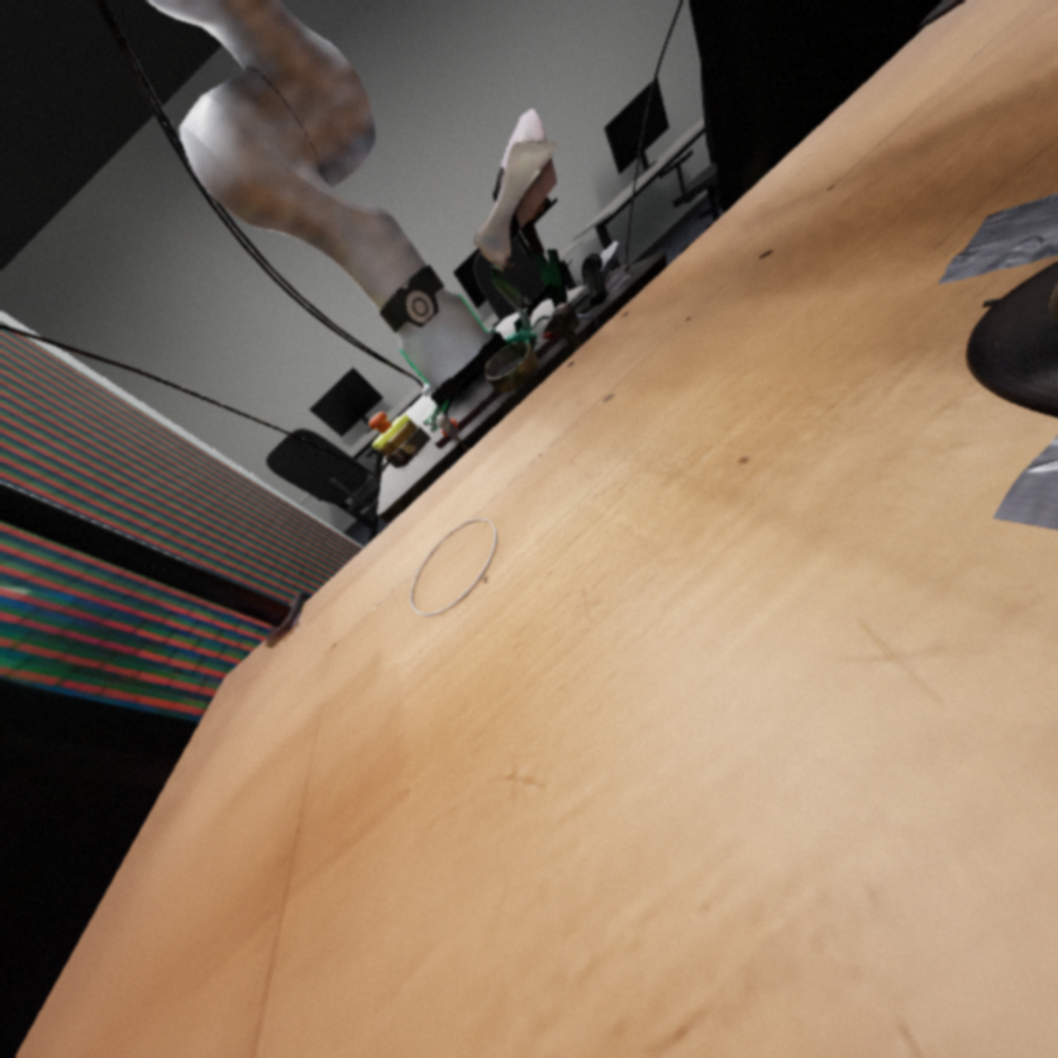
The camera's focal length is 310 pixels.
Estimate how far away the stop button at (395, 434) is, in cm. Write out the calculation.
Real size ≈ 8.9 cm
Opposite edges: (378, 452), (411, 419)
Size in the image = √((411 − 378)² + (452 − 419)²) = 47 px
Depth = focal length × real size ÷ size in the image = 310 × 8.9 ÷ 47 = 58.7 cm
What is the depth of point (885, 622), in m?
0.077
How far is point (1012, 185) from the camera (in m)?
0.138
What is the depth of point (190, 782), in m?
0.252
